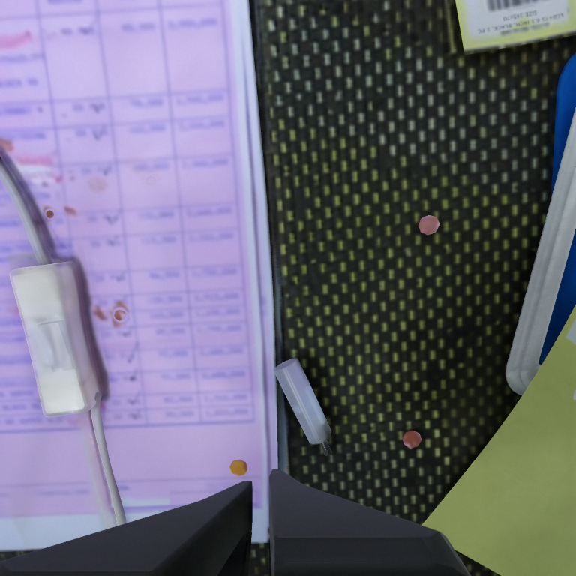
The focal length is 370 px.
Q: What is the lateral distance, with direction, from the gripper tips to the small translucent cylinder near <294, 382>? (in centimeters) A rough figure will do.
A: 1 right
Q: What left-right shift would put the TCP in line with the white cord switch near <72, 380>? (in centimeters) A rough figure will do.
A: 8 left
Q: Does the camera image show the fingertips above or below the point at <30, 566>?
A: Above.
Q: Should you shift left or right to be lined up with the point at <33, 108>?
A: left
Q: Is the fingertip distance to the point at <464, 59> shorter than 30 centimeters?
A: Yes.
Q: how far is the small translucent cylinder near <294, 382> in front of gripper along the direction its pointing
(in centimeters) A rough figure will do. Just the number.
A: 4
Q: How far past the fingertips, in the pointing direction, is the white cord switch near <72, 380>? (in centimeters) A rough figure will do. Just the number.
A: 4
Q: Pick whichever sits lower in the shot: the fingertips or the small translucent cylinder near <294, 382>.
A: The fingertips.
